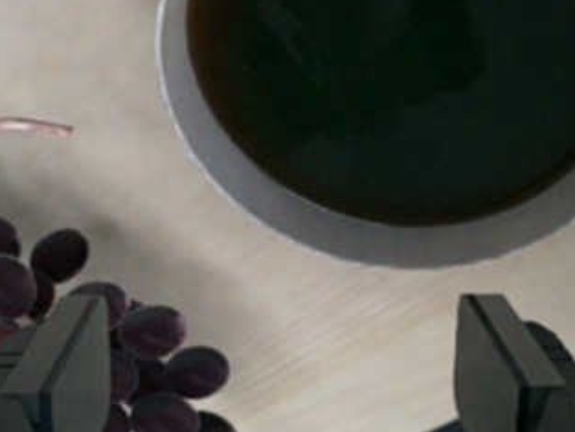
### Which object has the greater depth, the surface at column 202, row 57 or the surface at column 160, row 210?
the surface at column 160, row 210

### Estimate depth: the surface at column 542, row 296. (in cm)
roughly 31.6cm

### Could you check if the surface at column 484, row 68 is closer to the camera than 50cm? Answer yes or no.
yes

